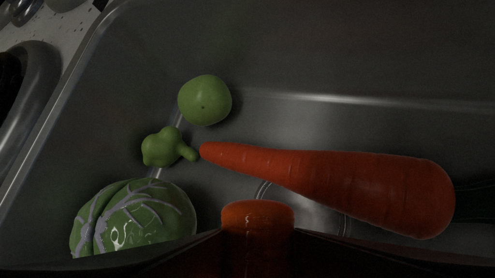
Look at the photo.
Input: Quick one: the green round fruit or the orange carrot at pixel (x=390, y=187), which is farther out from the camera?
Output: green round fruit
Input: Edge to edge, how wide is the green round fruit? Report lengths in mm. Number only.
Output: 35
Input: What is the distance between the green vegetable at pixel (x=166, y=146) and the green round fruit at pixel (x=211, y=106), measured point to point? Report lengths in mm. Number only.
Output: 44
